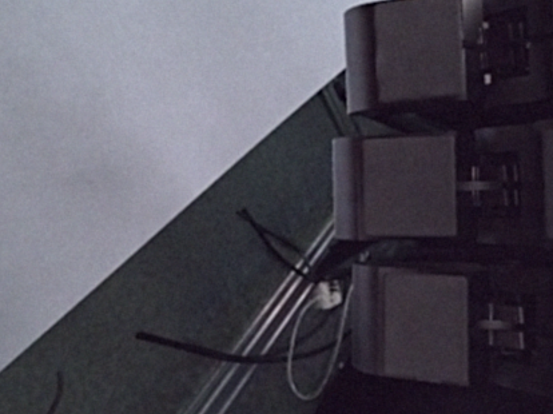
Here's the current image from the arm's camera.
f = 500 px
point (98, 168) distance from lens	0.205 m
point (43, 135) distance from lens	0.189 m
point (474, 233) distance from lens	0.144 m
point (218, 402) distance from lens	1.026 m
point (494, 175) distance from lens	0.142 m
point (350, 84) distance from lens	0.143 m
